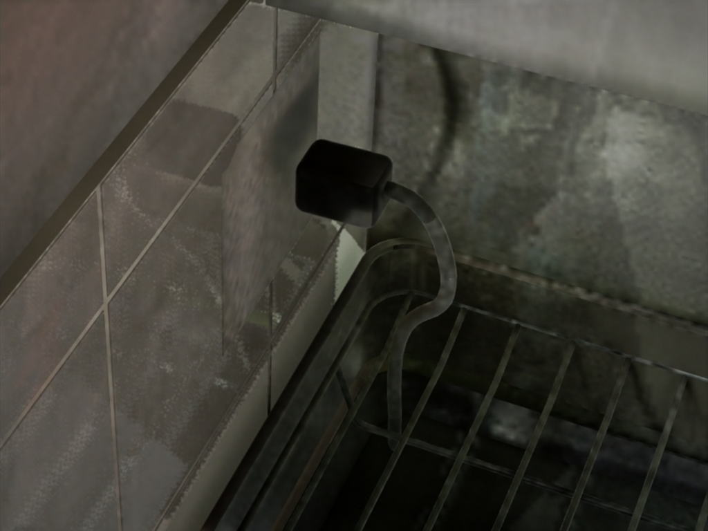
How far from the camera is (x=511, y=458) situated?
1.002m

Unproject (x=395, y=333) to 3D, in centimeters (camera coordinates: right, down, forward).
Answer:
(2.0, 3.3, 87.2)

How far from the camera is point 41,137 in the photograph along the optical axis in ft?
1.895

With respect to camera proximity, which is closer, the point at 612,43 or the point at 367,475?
the point at 612,43

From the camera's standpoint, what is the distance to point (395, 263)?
97.0cm

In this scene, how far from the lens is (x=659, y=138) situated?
0.868 metres

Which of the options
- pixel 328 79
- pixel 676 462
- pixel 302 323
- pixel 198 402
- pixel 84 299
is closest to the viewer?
pixel 84 299

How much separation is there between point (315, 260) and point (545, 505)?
19.7 cm

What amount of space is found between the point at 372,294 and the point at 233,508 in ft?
0.593

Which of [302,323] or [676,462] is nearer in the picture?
[302,323]

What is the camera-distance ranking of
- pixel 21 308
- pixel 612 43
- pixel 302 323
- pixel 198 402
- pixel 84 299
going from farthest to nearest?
pixel 302 323, pixel 198 402, pixel 612 43, pixel 84 299, pixel 21 308

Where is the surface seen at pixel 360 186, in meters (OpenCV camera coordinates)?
(0.003, -0.033, 0.755)

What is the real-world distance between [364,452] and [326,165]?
10.93 inches

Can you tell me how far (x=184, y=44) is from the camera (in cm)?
67.2

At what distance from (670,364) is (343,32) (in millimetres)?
258

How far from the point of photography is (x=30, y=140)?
0.571m

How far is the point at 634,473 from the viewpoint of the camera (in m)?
0.992

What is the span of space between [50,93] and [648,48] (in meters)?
0.226

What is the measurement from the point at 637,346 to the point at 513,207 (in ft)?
0.333

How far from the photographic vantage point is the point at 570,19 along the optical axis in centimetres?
67.3

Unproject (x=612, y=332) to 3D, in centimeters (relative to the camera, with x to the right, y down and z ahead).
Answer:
(13.5, 3.5, 95.1)

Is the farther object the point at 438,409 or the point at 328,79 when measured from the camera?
the point at 438,409

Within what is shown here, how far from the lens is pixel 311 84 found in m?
0.811
